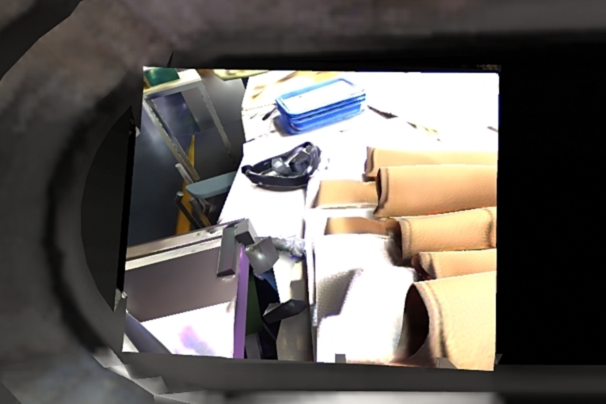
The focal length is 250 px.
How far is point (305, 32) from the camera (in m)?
0.018
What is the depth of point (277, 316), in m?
0.352
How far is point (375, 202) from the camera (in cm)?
50.8
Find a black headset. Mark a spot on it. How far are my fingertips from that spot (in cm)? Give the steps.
Where the fingertips would meet: at (390, 369), depth ≈ 18.5 cm
Black headset: at (303, 170), depth ≈ 57.4 cm
Ahead = object depth − fingertip depth = 57.4 − 18.5 = 38.9 cm
Right of the fingertips ≈ -10.4 cm
Down from the fingertips ≈ -23.2 cm
Distance = √(ahead² + right² + down²) = √(38.9² + (-10.4)² + (-23.2)²) = 46.5 cm
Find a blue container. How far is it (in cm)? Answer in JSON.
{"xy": [314, 119], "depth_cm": 82.9}
